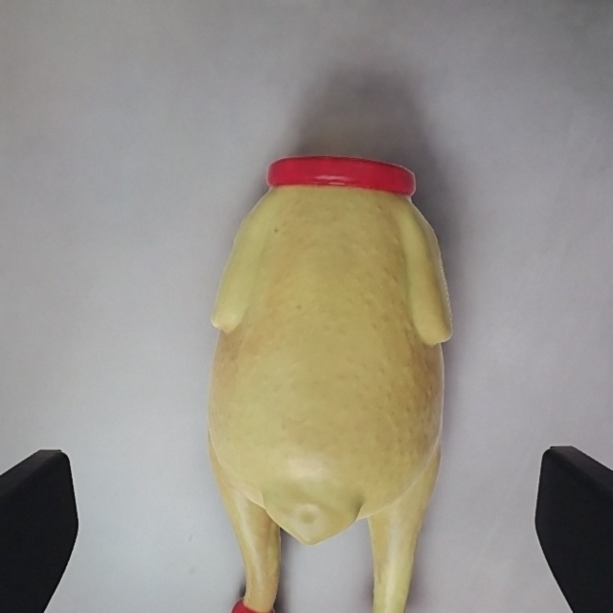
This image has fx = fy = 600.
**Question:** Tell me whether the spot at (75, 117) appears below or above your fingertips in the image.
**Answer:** The spot at (75, 117) appears above the fingertips in the image.

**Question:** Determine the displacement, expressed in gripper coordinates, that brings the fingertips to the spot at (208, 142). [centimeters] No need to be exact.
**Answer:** You'd move 4 cm to the left, 6 cm up and 14 cm forward.

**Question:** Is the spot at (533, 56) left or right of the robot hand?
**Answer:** That's right.

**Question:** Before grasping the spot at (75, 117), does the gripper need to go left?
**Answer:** Yep.

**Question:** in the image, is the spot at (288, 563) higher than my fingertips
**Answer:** Nope.

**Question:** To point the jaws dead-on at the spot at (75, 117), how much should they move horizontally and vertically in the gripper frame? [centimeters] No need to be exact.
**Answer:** In the gripper's own frame, pointing the fingers straight at the spot at (75, 117) calls for a shift of 9 cm to the left and 7 cm up.

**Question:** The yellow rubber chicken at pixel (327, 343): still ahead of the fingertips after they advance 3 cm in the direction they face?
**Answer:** Yep.

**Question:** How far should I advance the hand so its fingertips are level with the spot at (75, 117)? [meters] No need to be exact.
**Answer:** Around 0.14 m forward.

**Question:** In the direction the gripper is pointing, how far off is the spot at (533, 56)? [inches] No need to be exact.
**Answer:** About 5 in, forward only.

